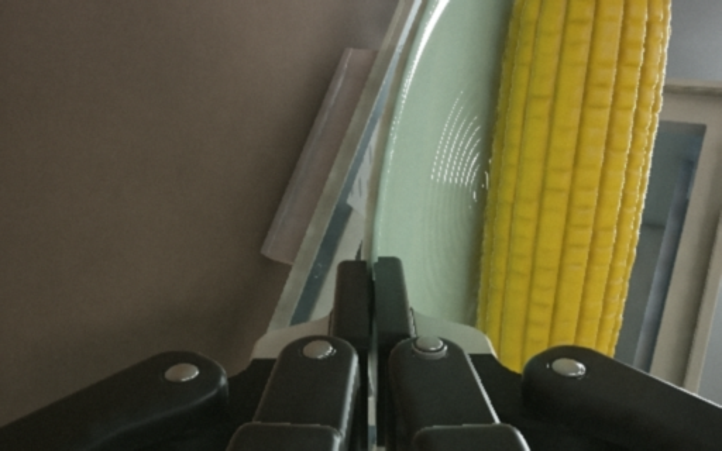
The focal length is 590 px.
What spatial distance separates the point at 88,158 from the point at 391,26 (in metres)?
0.17

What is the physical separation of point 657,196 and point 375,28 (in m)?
0.29

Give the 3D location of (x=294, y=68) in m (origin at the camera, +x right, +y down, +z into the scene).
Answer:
(-0.034, -0.080, 0.300)

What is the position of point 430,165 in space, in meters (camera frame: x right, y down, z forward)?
(0.020, -0.017, 0.167)

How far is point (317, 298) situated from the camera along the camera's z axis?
0.932ft

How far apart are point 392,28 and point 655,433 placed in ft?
0.89

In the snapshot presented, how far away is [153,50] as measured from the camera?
22.7 cm

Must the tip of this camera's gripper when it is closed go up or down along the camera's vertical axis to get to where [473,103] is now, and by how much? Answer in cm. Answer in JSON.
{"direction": "up", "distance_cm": 5.5}

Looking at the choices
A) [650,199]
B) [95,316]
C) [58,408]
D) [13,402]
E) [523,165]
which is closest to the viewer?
[58,408]

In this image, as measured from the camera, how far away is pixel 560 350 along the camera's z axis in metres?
0.09

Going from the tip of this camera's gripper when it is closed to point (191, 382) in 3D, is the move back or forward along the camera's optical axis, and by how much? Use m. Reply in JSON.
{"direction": "back", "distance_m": 0.054}

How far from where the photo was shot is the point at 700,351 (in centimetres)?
32.6

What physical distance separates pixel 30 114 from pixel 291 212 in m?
0.14

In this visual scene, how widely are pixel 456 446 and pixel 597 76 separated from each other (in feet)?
0.44

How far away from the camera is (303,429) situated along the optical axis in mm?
64

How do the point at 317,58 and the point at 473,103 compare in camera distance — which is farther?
the point at 317,58

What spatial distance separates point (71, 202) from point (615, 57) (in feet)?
0.60

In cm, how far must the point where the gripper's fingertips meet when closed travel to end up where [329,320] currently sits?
2.7

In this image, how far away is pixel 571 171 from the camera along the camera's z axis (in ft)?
0.57

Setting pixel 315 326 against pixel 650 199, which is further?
pixel 650 199

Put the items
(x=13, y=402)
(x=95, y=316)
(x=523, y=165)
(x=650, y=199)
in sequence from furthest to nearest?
(x=650, y=199) → (x=95, y=316) → (x=13, y=402) → (x=523, y=165)

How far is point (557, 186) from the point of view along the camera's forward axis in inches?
6.86

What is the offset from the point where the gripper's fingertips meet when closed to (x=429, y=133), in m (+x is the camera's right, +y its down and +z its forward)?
(0.017, -0.042, 0.030)

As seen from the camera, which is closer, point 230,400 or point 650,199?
point 230,400

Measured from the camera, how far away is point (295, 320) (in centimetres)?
27.3

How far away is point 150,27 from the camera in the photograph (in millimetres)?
224

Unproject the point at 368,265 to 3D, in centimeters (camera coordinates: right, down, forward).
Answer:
(0.2, 0.8, 12.4)
